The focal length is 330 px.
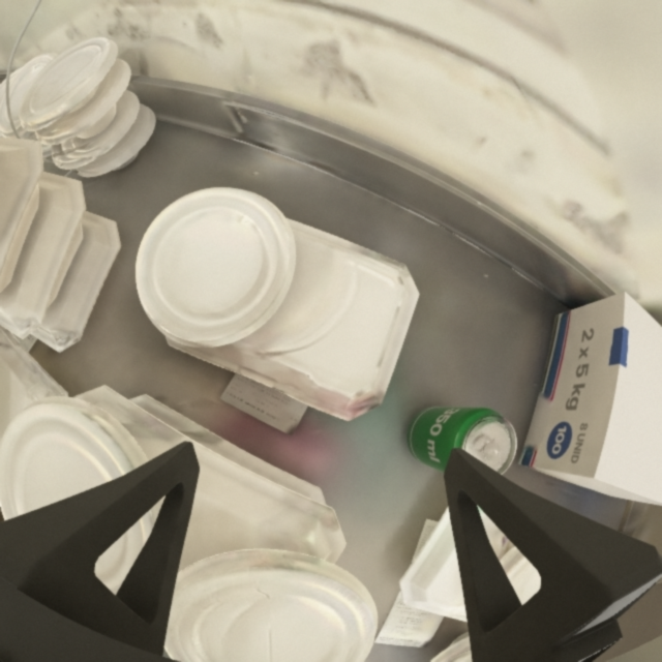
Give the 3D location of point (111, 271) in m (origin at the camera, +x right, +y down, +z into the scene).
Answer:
(-0.271, -0.073, 0.345)

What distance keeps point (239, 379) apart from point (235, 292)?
0.403 ft

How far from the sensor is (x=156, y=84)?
1.086 feet

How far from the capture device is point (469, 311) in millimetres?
390

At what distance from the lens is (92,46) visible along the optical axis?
0.675ft

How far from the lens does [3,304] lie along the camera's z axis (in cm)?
19.5

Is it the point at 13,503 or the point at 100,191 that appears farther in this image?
the point at 100,191

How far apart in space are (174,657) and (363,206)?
475mm

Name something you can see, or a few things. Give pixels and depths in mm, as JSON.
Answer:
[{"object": "white bowl", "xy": [92, 65], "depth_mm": 203}]

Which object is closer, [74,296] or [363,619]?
[363,619]

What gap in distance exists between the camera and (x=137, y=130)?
1.099 feet

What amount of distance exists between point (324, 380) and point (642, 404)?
0.36m

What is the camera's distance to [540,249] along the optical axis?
0.36m

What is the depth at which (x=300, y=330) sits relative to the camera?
28.2cm

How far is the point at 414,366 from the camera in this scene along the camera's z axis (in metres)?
0.37

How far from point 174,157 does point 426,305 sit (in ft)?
1.29

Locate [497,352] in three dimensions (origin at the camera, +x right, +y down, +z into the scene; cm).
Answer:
(20.9, 2.7, 38.4)

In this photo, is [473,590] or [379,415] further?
[379,415]
